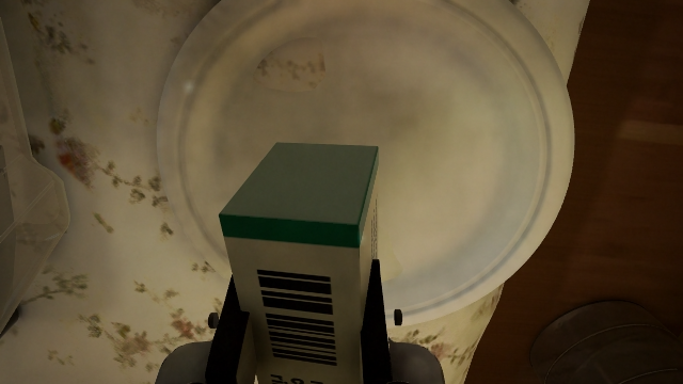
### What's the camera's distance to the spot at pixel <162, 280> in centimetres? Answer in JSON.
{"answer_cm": 32.2}

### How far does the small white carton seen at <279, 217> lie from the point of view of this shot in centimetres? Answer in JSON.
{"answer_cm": 8.5}

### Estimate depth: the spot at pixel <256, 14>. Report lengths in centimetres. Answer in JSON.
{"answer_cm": 20.2}

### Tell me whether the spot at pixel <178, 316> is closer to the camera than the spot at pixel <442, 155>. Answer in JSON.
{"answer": false}

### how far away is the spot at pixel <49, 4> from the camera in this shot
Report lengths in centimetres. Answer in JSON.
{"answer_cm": 22.5}

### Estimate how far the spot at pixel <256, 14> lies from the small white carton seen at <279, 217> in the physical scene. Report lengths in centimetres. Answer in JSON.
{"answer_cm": 15.5}

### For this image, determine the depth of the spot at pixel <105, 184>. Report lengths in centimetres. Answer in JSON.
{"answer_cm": 28.5}

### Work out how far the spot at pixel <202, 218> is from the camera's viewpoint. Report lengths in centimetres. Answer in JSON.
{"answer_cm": 26.7}

